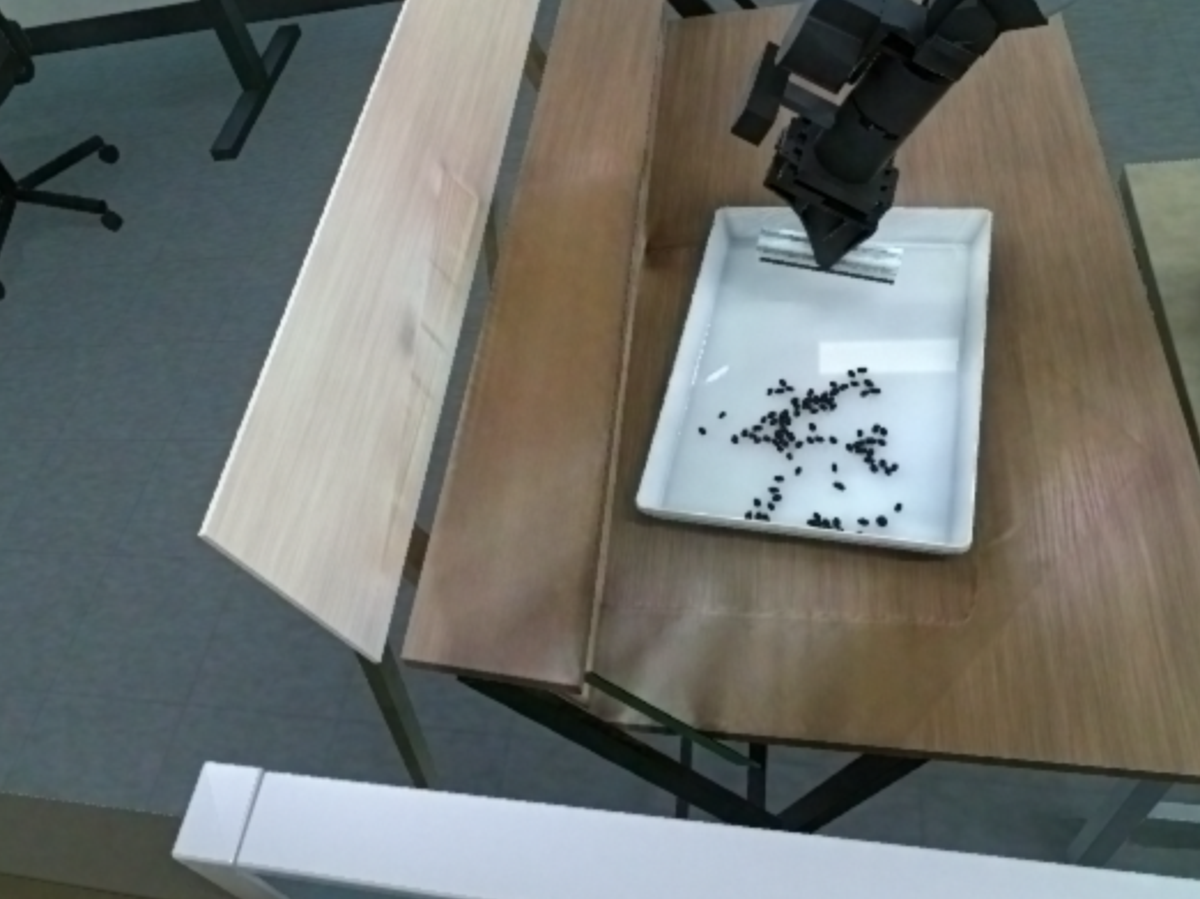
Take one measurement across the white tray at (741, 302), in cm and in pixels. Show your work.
Actual span ≈ 25.8 cm
Edges: (673, 363), (981, 383)
Span in the image = √((981 - 673)² + (383 - 363)²) = 309 px
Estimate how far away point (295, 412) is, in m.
0.706
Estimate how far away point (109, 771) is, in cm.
171.0
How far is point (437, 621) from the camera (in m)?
0.698
